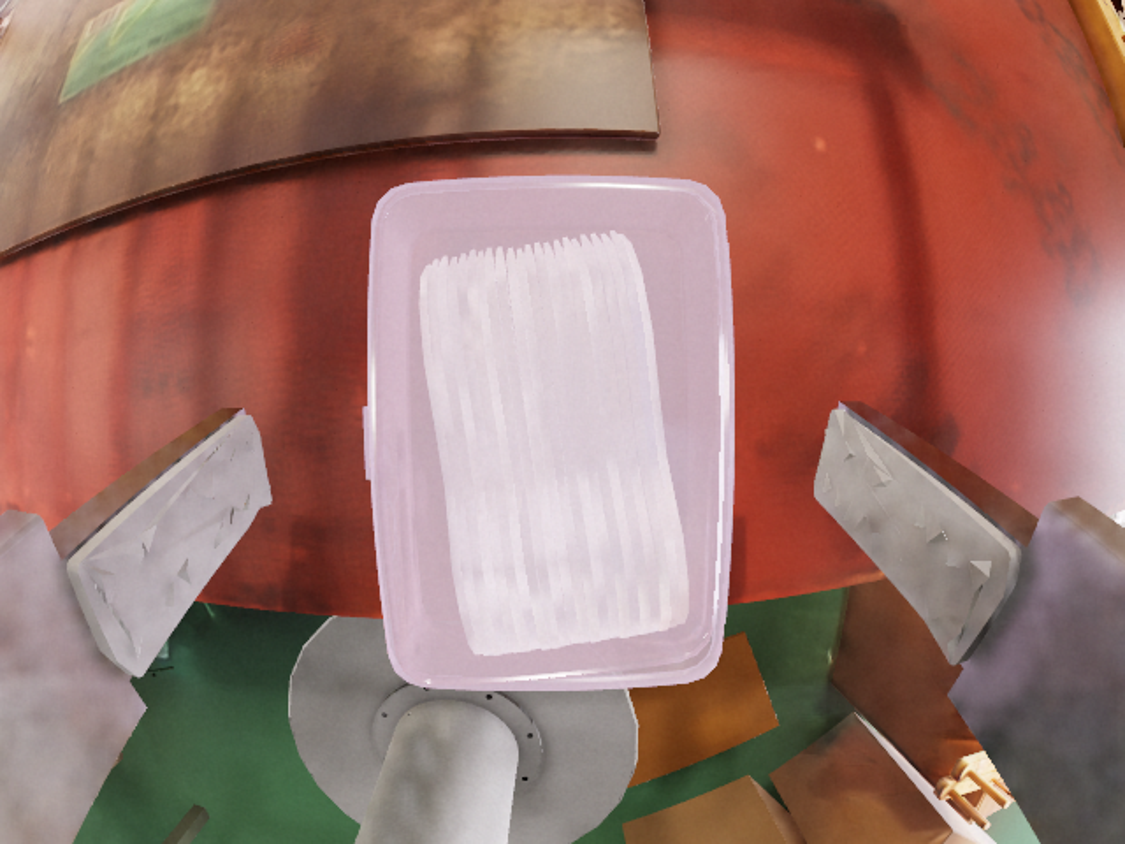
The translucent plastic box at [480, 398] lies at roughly 77 millimetres from the camera.
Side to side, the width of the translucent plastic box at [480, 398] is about 58 millimetres.
